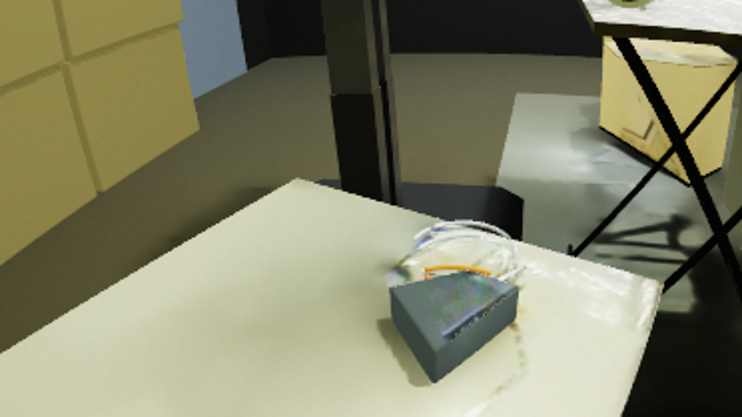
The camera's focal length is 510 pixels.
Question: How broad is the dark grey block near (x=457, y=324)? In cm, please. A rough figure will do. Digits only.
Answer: 7

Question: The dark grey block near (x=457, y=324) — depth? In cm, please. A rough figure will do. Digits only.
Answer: 30

